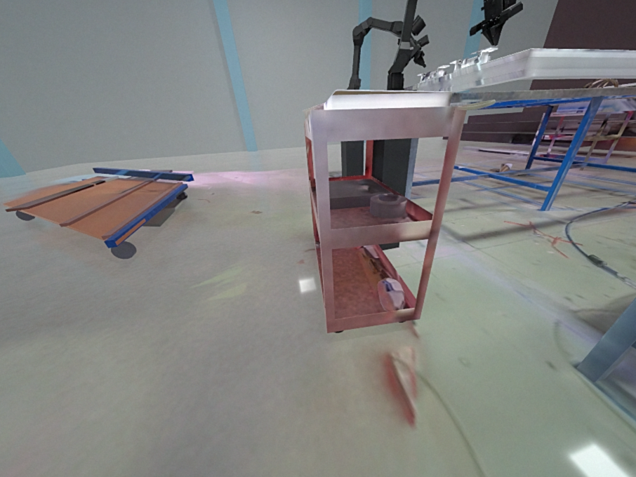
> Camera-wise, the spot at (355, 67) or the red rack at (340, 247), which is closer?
red rack at (340, 247)
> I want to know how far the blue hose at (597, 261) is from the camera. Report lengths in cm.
91.7
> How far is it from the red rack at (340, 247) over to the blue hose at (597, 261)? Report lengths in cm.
138.3
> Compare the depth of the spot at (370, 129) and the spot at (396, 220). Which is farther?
spot at (396, 220)
